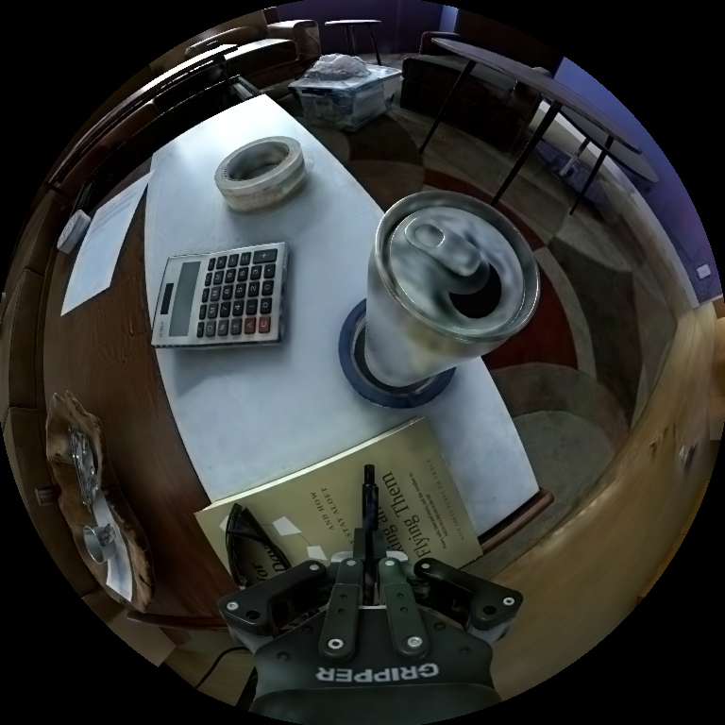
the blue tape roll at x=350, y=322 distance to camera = 19.4 centimeters
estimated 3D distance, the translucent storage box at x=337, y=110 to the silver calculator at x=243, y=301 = 108.6 centimeters
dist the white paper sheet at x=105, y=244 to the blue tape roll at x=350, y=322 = 49.9 centimeters
